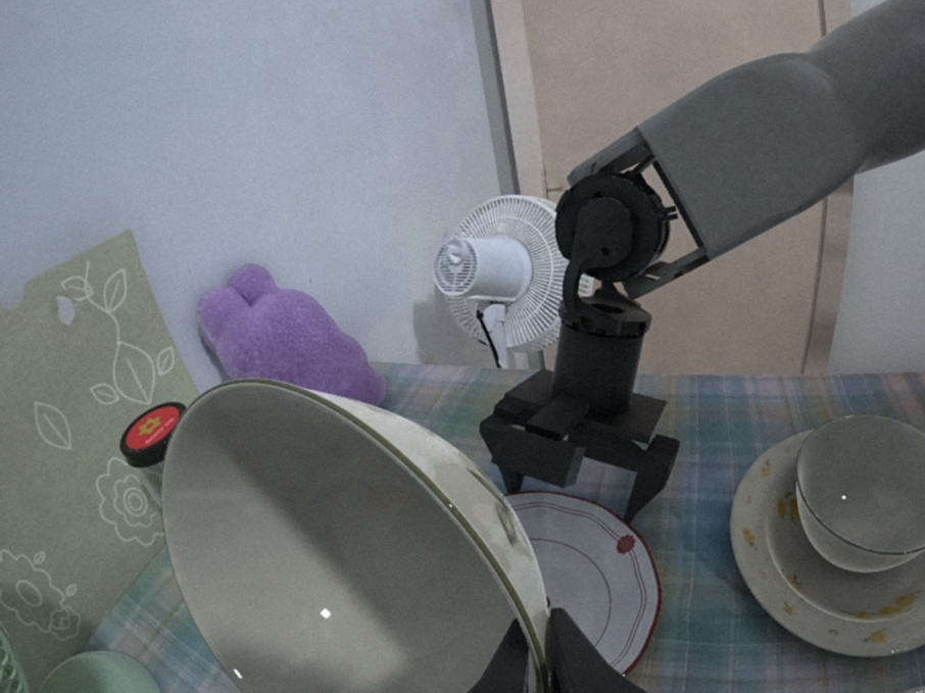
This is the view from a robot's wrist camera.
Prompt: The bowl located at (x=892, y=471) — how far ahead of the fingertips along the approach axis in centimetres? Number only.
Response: 17.3

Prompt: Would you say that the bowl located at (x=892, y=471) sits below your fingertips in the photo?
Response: no

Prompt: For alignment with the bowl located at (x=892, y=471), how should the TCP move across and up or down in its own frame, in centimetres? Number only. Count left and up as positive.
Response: -28.6, -6.7

